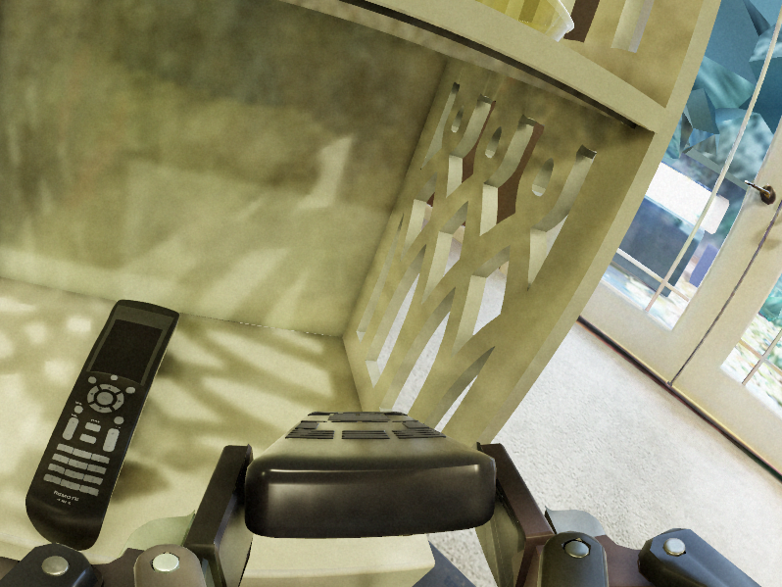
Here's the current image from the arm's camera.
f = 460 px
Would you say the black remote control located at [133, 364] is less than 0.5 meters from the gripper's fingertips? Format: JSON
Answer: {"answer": true}
